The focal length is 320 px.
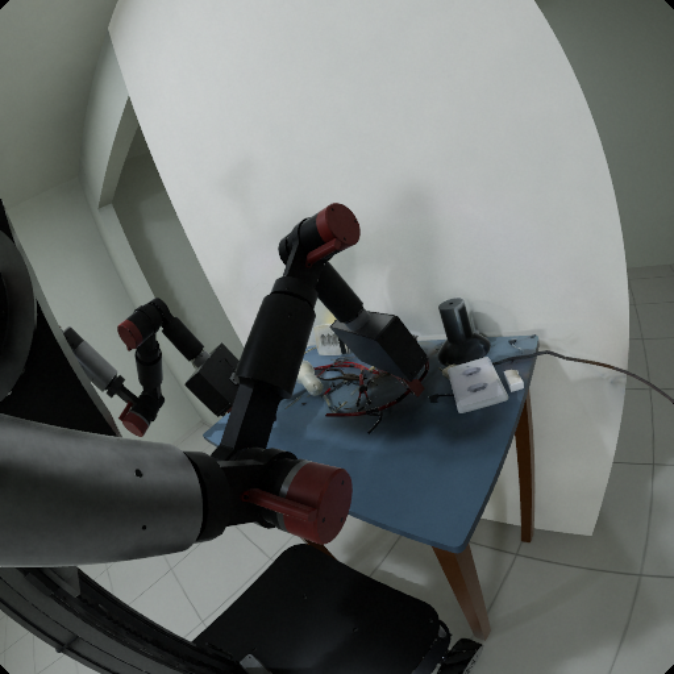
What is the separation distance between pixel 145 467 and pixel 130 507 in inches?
0.87

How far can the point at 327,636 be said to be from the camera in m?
0.548

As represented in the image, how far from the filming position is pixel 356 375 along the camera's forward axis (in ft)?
2.310

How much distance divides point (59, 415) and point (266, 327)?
22.6cm

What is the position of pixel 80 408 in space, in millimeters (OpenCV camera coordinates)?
(-244, 68, 236)

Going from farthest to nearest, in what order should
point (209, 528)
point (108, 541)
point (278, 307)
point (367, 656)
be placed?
point (367, 656) > point (278, 307) > point (209, 528) > point (108, 541)

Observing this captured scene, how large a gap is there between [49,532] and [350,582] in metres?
0.855

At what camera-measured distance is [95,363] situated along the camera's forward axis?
1.942ft

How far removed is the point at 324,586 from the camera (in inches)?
27.38

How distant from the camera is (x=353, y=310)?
1.419 ft

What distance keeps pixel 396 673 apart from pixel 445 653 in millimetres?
226

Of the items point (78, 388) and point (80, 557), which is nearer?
point (80, 557)

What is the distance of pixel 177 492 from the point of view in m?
0.131

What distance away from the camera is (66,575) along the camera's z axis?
0.751 feet

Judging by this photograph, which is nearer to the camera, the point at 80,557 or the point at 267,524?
the point at 80,557

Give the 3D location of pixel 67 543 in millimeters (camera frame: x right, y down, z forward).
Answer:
(-102, 78, 75)

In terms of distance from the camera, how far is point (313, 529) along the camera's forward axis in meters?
0.194
